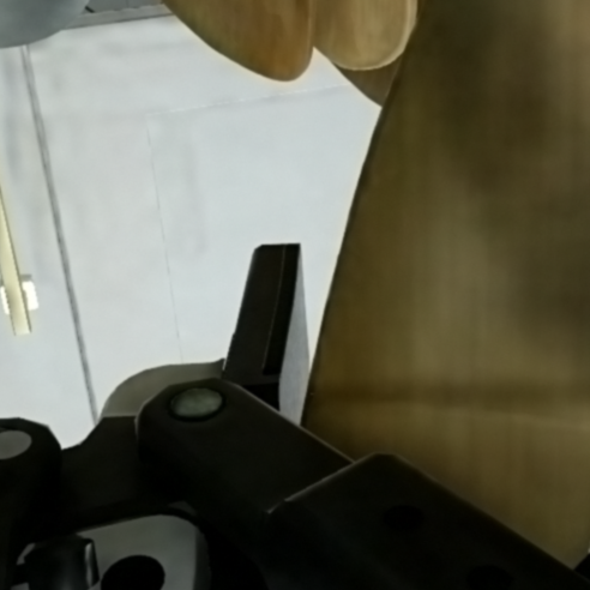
Estimate how far the spot at 58,527 lies from the spot at 456,503 in the physical scene.
=> The distance from the spot at 456,503 to the spot at 58,527 is 3.8 cm.
am i right that the spot at 167,415 is further from camera than the spot at 228,76
Write 1 for yes and 0 for no.
=> 0
Along the viewing direction, how far away is the spot at 206,92?
=> The image puts the spot at 206,92 at a depth of 65.9 cm.
Quick one: depth of the spot at 369,312?
=> Seen from the camera, the spot at 369,312 lies at a depth of 11.0 cm.
Let me know how far beyond the spot at 58,527 the spot at 272,112 sits along the viewing direction.
=> The additional distance from the camera to the spot at 272,112, beyond the spot at 58,527, is 57.8 cm.
What is the distance between the spot at 228,76 and the spot at 206,92, measured point to point?
=> distance from the spot at 228,76 to the spot at 206,92 is roughly 1.6 cm
